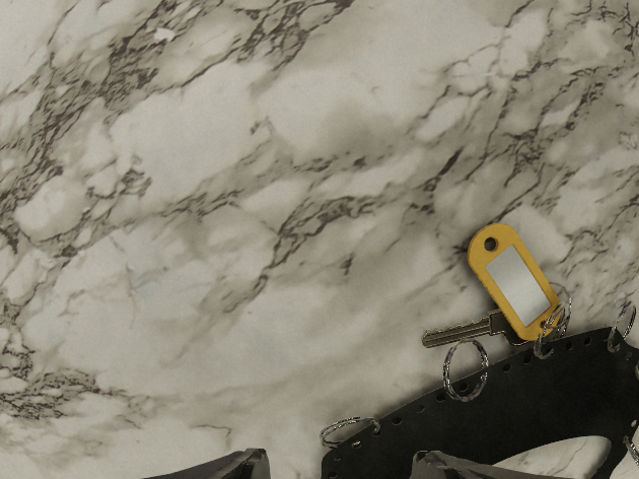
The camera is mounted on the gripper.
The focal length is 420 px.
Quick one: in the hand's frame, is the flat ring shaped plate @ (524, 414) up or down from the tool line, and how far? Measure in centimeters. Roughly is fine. It's 4 centimeters down.
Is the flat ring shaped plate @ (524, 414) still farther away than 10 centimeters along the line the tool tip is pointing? no
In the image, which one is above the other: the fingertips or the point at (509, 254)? In the image, the point at (509, 254) is above the fingertips.
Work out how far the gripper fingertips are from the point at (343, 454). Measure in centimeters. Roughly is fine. It's 8 centimeters.
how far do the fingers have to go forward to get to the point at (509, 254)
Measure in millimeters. 66 millimeters forward.
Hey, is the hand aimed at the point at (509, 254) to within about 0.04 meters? no
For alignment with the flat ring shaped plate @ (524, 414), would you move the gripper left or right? Right, I think.
